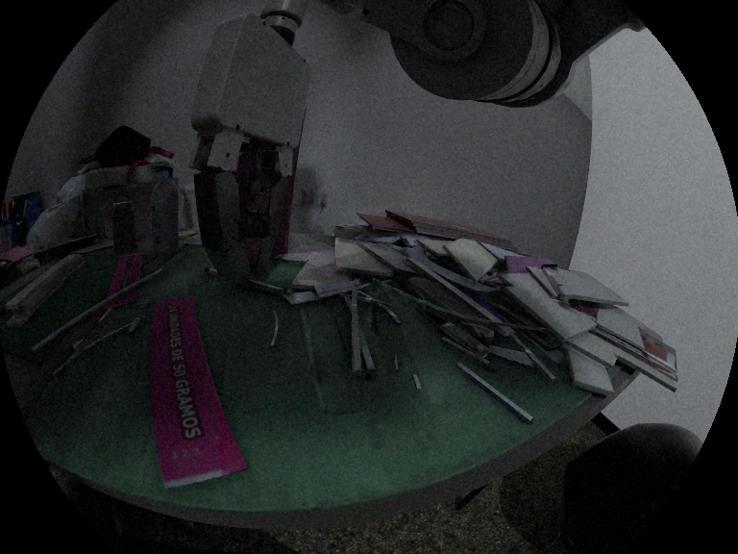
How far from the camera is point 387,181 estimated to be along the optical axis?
2.490ft

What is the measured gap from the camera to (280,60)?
19.8 centimetres

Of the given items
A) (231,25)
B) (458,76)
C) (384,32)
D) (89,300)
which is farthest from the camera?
(384,32)

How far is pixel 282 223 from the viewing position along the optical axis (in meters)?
0.393

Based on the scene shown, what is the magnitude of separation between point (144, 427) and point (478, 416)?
0.206m

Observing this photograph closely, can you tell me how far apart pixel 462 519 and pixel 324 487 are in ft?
2.993

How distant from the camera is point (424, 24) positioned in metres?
0.084

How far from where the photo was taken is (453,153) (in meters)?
0.785

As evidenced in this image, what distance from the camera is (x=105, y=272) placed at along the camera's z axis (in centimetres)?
23.5

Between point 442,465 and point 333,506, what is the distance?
0.200 feet

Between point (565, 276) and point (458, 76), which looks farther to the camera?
point (565, 276)

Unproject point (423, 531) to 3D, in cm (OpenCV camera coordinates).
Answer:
(17.1, 80.2, 51.6)

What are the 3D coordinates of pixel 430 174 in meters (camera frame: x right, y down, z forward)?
(0.205, -0.339, 0.791)

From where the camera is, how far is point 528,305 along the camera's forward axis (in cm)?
26.6

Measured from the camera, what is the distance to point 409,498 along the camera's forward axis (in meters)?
0.092

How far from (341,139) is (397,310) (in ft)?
1.944

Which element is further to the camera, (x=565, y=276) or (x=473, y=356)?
(x=565, y=276)
